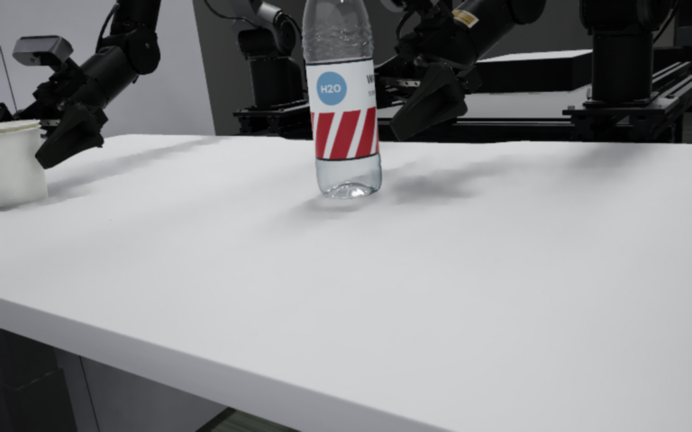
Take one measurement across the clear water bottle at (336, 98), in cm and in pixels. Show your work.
Real span ≈ 6.2 cm
Edges: (309, 100), (375, 96)
Span in the image = sqrt((375 - 309)^2 + (100 - 96)^2) = 66 px
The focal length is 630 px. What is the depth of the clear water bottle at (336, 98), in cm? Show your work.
Depth = focal length * real span / span in the image = 630 * 6.2 / 66 = 59.2 cm
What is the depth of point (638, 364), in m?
0.28
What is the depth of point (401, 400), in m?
0.27
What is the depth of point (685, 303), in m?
0.33
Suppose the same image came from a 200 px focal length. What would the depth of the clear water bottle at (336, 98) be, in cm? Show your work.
Depth = focal length * real span / span in the image = 200 * 6.2 / 66 = 18.8 cm
